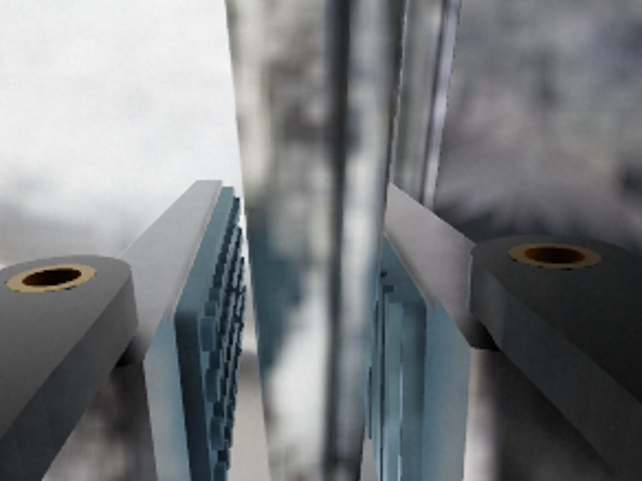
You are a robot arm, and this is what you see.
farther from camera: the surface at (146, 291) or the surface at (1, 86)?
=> surface at (1, 86)
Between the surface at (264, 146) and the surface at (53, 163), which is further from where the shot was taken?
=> surface at (53, 163)
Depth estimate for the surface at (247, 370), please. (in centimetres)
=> 23
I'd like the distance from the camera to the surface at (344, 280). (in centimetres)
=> 6
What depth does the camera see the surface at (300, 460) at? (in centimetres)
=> 8
